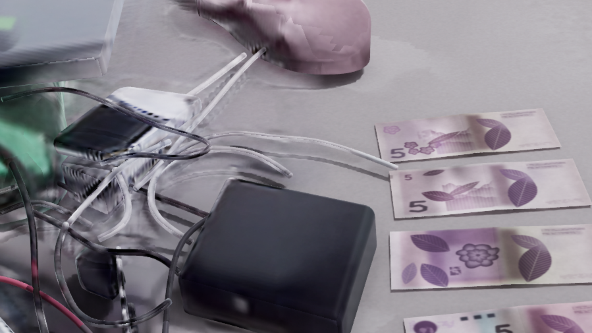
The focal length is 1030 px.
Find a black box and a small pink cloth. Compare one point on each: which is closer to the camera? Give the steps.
Black box: pixel (276, 239), depth ≈ 64.4 cm
Small pink cloth: pixel (314, 9), depth ≈ 88.8 cm
Depths: 64.4 < 88.8
Closer: black box
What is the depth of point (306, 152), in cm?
79.7
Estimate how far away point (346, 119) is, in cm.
84.0
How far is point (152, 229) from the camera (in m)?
0.720
